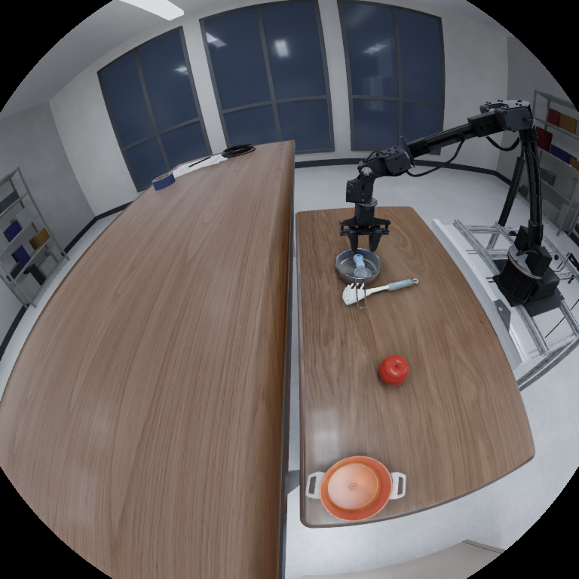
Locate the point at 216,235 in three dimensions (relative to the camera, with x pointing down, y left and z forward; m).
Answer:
(-0.116, 0.157, 0.478)

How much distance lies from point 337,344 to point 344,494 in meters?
0.233

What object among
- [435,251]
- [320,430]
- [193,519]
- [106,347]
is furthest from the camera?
[435,251]

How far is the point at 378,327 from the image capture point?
382 millimetres

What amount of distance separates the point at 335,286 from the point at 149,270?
0.388 metres

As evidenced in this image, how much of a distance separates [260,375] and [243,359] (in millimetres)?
30

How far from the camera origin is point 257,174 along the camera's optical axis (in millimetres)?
740

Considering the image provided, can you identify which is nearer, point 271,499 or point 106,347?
point 271,499

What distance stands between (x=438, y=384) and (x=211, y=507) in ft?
1.133

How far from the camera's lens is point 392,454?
0.237 metres

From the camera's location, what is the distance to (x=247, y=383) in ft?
0.809

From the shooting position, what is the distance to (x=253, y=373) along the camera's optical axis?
254 mm

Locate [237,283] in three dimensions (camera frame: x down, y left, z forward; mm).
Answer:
(-10, 82, 363)

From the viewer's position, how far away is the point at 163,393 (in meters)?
0.243

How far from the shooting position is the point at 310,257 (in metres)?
0.535

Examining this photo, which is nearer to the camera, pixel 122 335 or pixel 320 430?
pixel 320 430

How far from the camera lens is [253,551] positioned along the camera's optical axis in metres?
0.115
